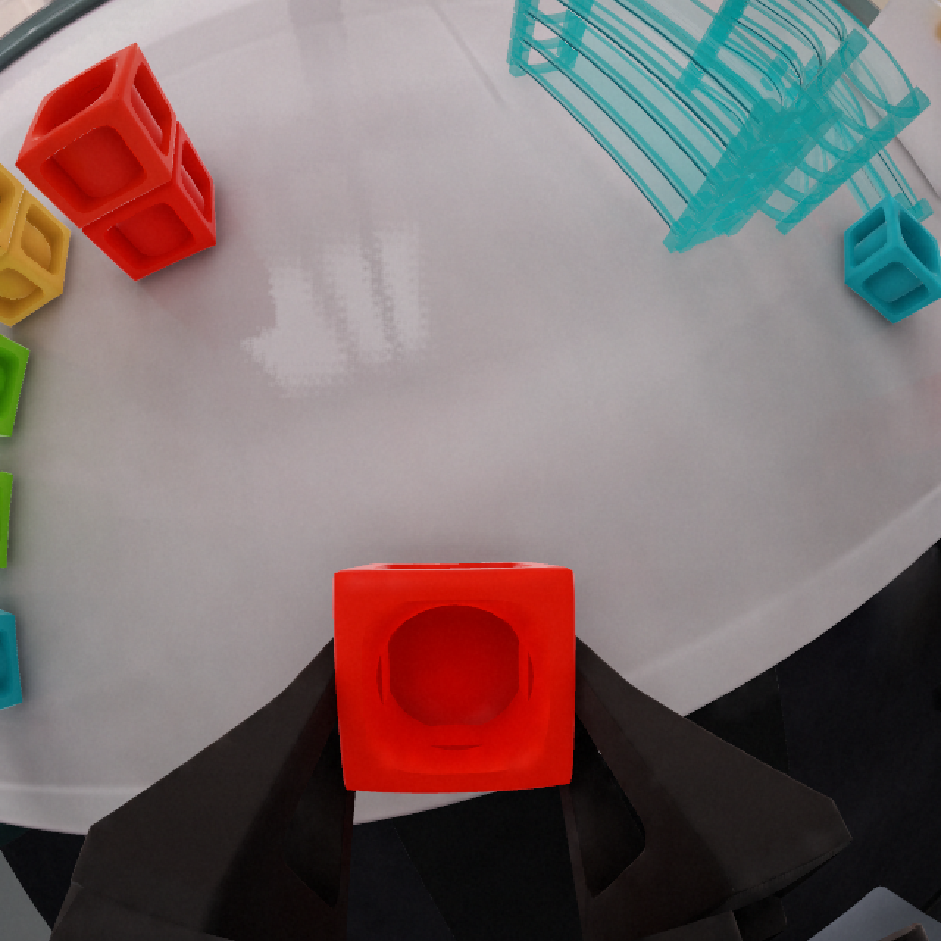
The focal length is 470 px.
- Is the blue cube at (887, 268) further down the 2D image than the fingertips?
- No.
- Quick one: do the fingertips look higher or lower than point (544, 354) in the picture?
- Lower.
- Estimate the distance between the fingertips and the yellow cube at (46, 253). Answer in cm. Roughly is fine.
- 26 cm.
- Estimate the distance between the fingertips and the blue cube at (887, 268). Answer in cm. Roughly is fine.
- 27 cm.
